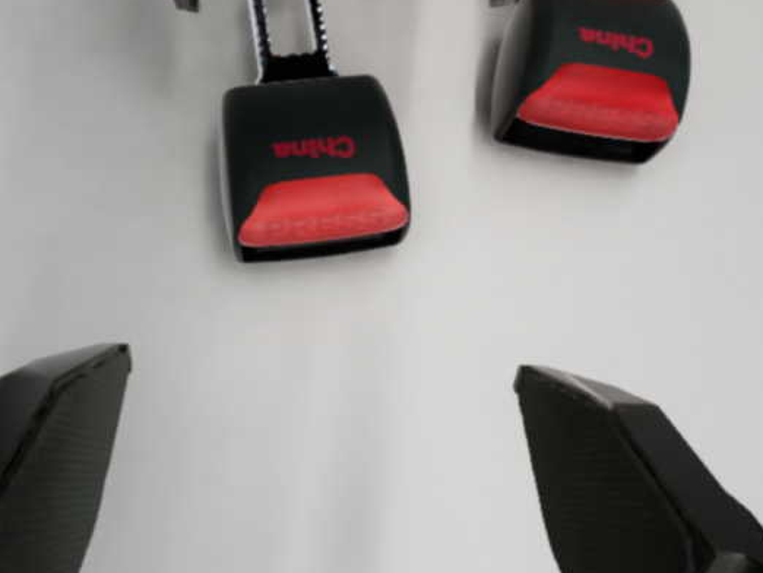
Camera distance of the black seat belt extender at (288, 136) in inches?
6.1
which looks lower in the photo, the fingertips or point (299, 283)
the fingertips
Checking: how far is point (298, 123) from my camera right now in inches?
6.2
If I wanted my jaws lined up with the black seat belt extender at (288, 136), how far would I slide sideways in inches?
left: 0.4
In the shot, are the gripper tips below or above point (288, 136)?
below
